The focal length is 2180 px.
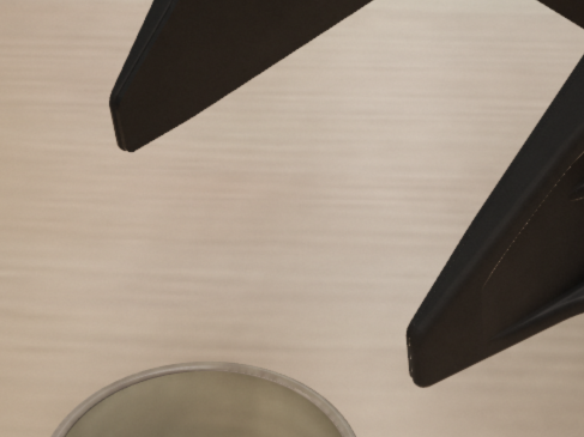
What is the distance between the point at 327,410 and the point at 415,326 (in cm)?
6.8

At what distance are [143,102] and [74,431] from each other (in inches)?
2.39

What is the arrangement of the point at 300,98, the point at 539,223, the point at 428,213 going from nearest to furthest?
1. the point at 539,223
2. the point at 428,213
3. the point at 300,98

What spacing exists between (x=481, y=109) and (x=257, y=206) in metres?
0.064

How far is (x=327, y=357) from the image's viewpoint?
461 millimetres

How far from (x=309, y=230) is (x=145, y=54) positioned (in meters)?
0.131

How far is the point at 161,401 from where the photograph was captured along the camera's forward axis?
15.73 inches

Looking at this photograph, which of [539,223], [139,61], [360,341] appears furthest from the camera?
[360,341]

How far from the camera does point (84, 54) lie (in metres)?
0.546

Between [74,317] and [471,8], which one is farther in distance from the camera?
[471,8]

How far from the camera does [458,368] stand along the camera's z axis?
33.1 centimetres

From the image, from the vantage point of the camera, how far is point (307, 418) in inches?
15.50

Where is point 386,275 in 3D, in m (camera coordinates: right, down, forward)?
(0.021, 0.013, 0.480)

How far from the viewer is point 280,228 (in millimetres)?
493

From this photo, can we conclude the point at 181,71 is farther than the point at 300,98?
No

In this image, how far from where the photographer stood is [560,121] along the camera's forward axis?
12.42 inches

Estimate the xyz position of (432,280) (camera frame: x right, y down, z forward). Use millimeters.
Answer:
(31, 14, 479)

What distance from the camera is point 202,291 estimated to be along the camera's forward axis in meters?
0.478

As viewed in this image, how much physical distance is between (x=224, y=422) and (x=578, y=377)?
0.088 meters

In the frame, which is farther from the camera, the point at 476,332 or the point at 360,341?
the point at 360,341

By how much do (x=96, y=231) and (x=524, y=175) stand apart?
0.633 ft

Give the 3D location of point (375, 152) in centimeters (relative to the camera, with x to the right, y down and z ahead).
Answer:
(2.0, -1.6, 51.4)

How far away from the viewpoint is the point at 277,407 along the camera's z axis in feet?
1.305
